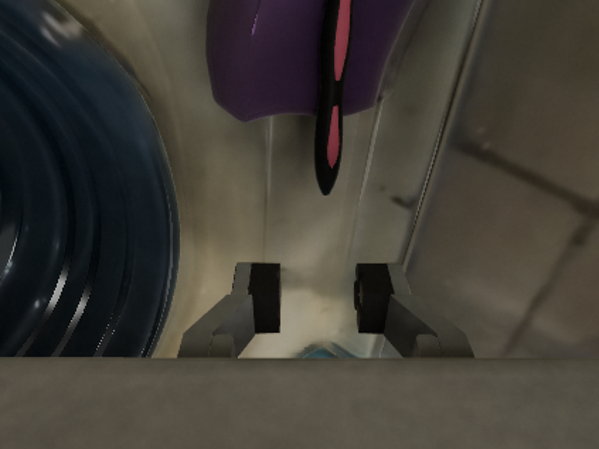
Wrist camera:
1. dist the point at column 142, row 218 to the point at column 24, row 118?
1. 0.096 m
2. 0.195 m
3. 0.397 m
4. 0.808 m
1.
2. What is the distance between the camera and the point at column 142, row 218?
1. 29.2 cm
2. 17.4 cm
1.
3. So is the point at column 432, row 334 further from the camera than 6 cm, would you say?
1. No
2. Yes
2.
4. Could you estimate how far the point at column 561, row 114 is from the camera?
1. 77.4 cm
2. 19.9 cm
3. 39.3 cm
2.
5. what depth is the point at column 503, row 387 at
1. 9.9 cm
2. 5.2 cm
1.
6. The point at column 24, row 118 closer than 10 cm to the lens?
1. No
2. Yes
1.
